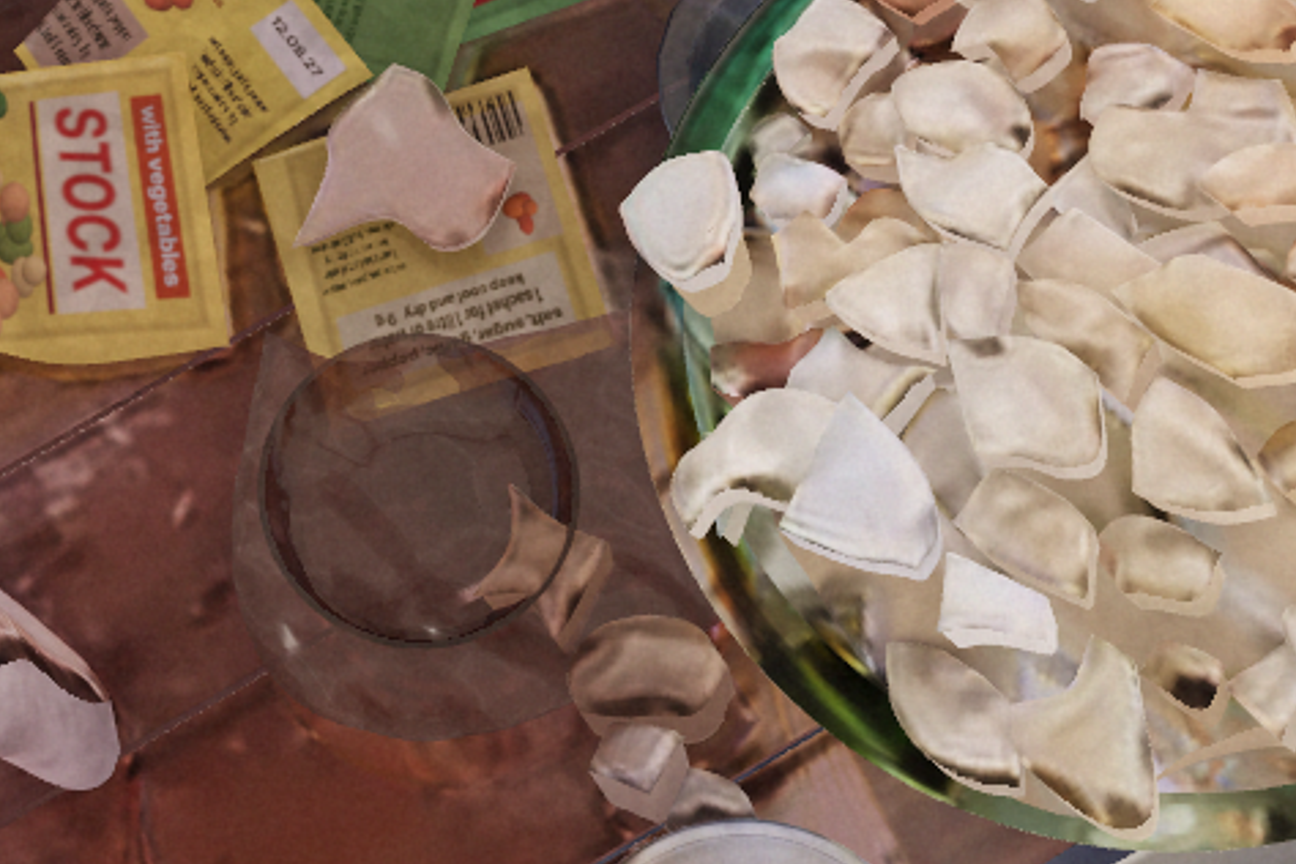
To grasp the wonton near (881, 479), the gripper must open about 0.032 metres.
